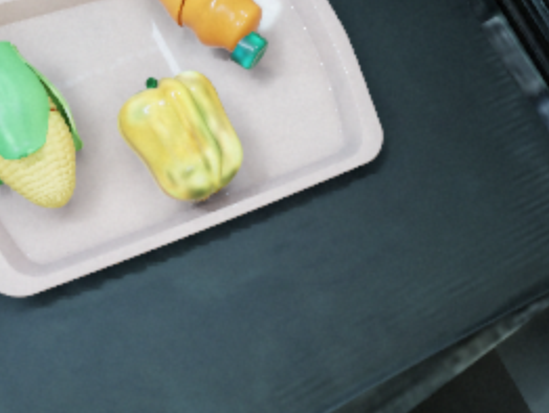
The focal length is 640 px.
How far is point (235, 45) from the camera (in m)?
0.34
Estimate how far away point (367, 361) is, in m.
0.34
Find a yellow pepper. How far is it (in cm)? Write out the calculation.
Position in the image: (183, 160)
Edge pixels: (146, 82), (223, 188)
Size in the image = sqrt((223 - 146)^2 + (188 - 82)^2) = 131 px
Real size: about 6.4 cm
Depth = focal length * real size / size in the image = 640 * 6.4 / 131 = 31.3 cm
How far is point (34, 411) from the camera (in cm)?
29.2
